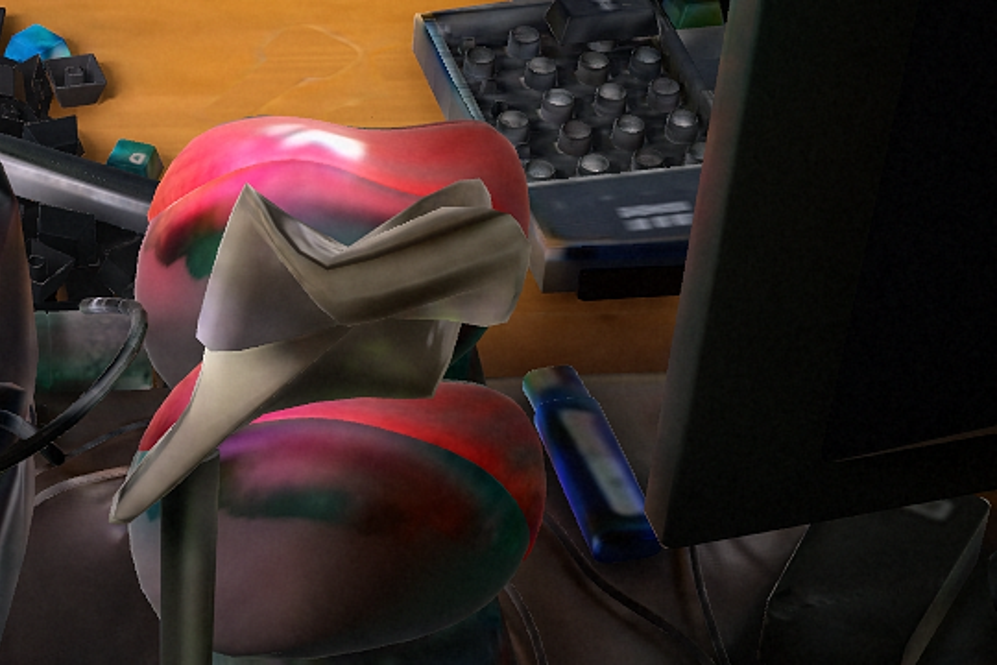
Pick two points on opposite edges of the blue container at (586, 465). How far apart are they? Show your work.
Physical size ≈ 2.1 cm
Edges: (559, 478), (622, 450)
Apparent size = sqrt((622 - 559)^2 + (478 - 450)^2) = 69 px
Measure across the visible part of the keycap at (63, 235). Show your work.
Physical size ≈ 1.8 cm
Edges: (39, 235), (95, 235)
Apparent size = 95 - 39 = 56 px
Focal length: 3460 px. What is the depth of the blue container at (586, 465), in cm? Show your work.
Depth = focal length * physical size / apparent size = 3460 * 2.1 / 69 = 105.3 cm
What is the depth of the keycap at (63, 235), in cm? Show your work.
Depth = focal length * physical size / apparent size = 3460 * 1.8 / 56 = 111.2 cm
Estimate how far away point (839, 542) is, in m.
0.98
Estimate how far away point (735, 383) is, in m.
0.88
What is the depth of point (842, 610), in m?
0.95
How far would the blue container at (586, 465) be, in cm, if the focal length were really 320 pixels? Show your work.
Depth = focal length * physical size / apparent size = 320 * 2.1 / 69 = 9.7 cm
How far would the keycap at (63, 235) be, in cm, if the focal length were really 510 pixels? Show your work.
Depth = focal length * physical size / apparent size = 510 * 1.8 / 56 = 16.4 cm
